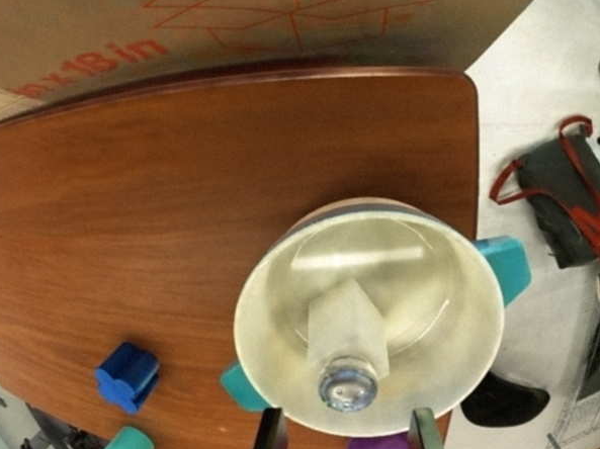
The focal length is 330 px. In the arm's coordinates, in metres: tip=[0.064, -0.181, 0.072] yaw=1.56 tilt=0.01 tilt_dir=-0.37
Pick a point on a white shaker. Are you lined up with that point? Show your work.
White shaker: at (355, 335)
Where the gripper would land: (347, 403)
Offset right in the image ~ 0.004 m
Offset up in the image ~ 0.019 m
Image right, in the arm's axes = (cos(yaw), sin(yaw)) = (cos(1.56), sin(1.56)) = (0.011, 1.000)
Image up, in the arm's axes = (-sin(yaw), cos(yaw)) = (-1.000, 0.011)
Move = offset right * image right + offset up * image up = 0.004 * (0.011, 1.000) + 0.019 * (-1.000, 0.011) = (-0.019, 0.004) m
New position = tip + move = (0.064, -0.181) + (-0.019, 0.004) = (0.045, -0.177) m
Length of the move = sqrt((-0.019)**2 + 0.004**2) = 0.019 m
Lined up (within 0.02 m)? 0.019 < 0.02, so yes
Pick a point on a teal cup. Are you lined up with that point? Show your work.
Teal cup: at (130, 445)
Where the gripper would land: (347, 403)
Offset right in the image ~ -0.198 m
Offset up in the image ~ -0.161 m
Image right, in the arm's axes = (cos(yaw), sin(yaw)) = (cos(1.56), sin(1.56)) = (0.011, 1.000)
Image up, in the arm's axes = (-sin(yaw), cos(yaw)) = (-1.000, 0.011)
Move = offset right * image right + offset up * image up = -0.198 * (0.011, 1.000) + (-0.161) * (-1.000, 0.011) = (0.159, -0.200) m
New position = tip + move = (0.064, -0.181) + (0.159, -0.200) = (0.223, -0.381) m
Length of the move = sqrt(0.159**2 + (-0.200)**2) = 0.256 m
Lined up (within 0.02 m)? 0.256 >= 0.02, so no
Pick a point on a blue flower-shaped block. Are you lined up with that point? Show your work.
Blue flower-shaped block: at (132, 371)
Where the gripper would land: (347, 403)
Offset right in the image ~ -0.150 m
Offset up in the image ~ -0.052 m (measured parallel to the ground, though from here the point appears above the landing spot)
Image right, in the arm's axes = (cos(yaw), sin(yaw)) = (cos(1.56), sin(1.56)) = (0.011, 1.000)
Image up, in the arm's axes = (-sin(yaw), cos(yaw)) = (-1.000, 0.011)
Move = offset right * image right + offset up * image up = -0.150 * (0.011, 1.000) + (-0.052) * (-1.000, 0.011) = (0.050, -0.151) m
New position = tip + move = (0.064, -0.181) + (0.050, -0.151) = (0.114, -0.332) m
Length of the move = sqrt(0.050**2 + (-0.151)**2) = 0.159 m
Lined up (within 0.02 m)? 0.159 >= 0.02, so no
